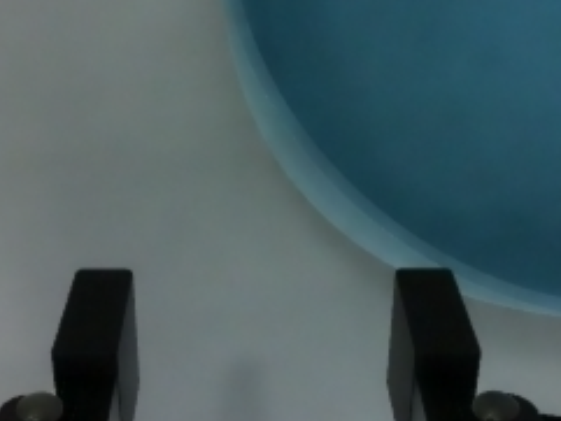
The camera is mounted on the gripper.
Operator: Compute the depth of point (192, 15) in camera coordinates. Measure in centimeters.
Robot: 26.4 centimeters
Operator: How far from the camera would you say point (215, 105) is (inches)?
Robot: 10.2 inches
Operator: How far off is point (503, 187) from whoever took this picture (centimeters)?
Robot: 26.4 centimeters
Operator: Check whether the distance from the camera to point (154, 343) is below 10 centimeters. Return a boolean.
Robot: false
